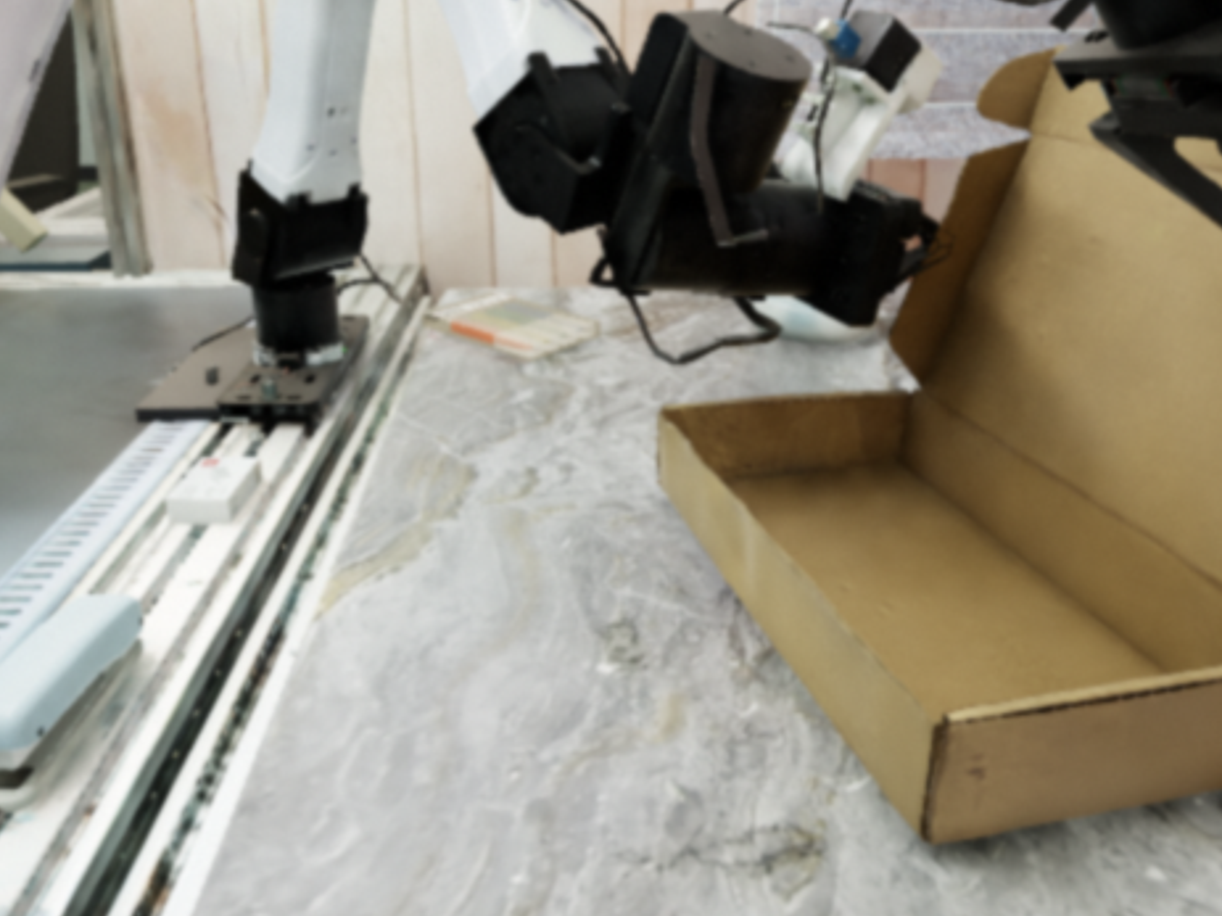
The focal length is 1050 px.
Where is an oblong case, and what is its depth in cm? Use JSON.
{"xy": [98, 645], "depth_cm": 43.8}
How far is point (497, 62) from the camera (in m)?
0.53
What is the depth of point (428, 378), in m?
0.80
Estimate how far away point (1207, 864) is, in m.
0.36
